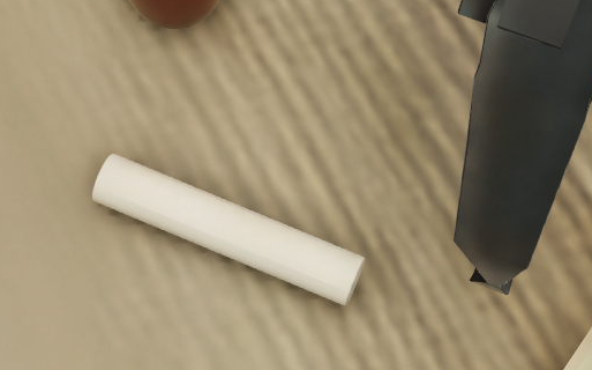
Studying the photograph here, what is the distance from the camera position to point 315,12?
0.347 metres

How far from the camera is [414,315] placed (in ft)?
1.067

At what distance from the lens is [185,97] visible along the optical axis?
1.113 feet

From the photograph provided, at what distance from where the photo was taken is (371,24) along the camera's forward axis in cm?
34.7

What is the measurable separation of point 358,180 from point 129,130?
41 millimetres

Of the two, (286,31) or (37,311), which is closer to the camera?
(37,311)

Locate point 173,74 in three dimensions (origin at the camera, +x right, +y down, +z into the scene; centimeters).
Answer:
(-2.2, -2.0, 34.1)

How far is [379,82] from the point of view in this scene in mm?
342

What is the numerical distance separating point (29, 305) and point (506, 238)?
9.5 cm

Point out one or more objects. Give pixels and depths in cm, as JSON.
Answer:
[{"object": "thin wooden stick", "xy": [195, 217], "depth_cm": 32.1}]

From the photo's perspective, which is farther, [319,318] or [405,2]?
[405,2]

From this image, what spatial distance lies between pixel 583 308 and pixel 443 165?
3.5 cm

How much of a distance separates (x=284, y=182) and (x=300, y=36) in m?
0.029

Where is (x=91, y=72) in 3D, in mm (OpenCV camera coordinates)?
(-37, -20, 340)

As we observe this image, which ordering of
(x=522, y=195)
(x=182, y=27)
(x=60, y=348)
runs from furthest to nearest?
(x=182, y=27), (x=60, y=348), (x=522, y=195)

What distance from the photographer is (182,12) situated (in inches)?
13.21

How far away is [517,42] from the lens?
10.14 inches

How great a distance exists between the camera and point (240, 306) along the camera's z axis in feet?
1.064
